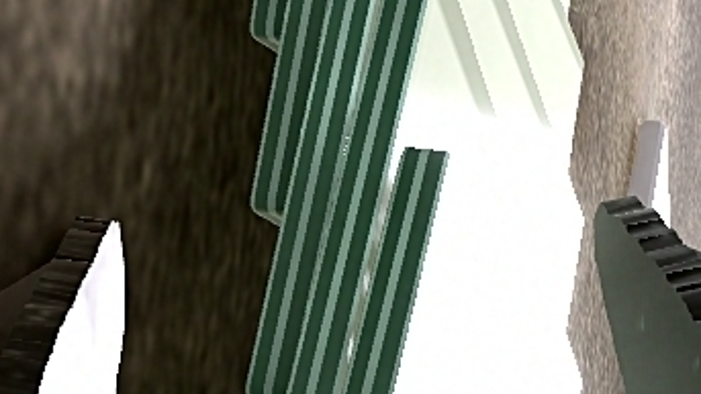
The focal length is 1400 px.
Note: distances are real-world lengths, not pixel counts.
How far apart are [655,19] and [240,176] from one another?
1.589 ft

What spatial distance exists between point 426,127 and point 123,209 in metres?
0.03

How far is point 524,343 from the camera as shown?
20.6cm

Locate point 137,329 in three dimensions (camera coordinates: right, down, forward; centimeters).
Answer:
(-2.3, 1.4, 15.1)

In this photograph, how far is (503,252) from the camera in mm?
182

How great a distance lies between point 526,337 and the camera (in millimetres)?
207

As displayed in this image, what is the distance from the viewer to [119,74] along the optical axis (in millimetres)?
142

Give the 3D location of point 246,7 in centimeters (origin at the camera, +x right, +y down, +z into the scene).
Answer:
(-1.3, -2.3, 17.2)

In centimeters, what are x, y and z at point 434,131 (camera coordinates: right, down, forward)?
(0.8, -0.6, 13.9)

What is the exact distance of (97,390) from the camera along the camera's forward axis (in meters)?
0.11

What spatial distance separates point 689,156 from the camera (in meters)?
0.91

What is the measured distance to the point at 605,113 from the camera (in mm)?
500

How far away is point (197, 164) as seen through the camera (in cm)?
16.2

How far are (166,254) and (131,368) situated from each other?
0.54 inches

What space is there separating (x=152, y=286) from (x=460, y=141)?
37 mm

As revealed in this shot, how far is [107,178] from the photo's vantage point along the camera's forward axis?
141 millimetres
